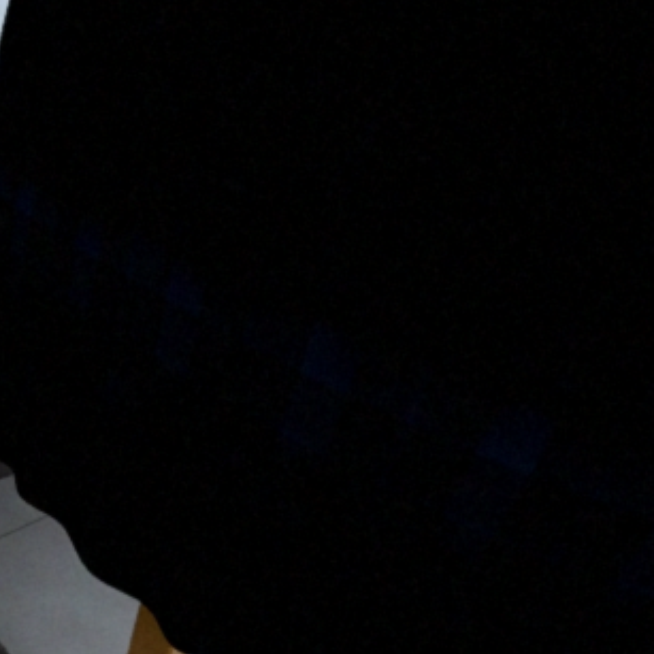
Prompt: how far the spot at (488, 407) from the spot at (226, 52)
Report lengths in m.
Response: 0.189

Prompt: Which has the lower depth value, the spot at (348, 437) or the spot at (488, 407)?
Response: spot at (488, 407)

Prompt: How much extra distance from the camera does the spot at (273, 540) have compared with the spot at (226, 52) (m)?
Response: 0.042

Prompt: From this vantage point, how far off is the spot at (488, 631) (m)?
Response: 0.203

Prompt: Could you work out the distance between the spot at (243, 367) and the spot at (488, 631) (m)?
Response: 0.171

Prompt: Report the depth value at the spot at (243, 367). Report lengths in m.
Response: 0.232

Prompt: What's the 3D distance the spot at (348, 437) to the spot at (420, 614) (m)?
Response: 0.096

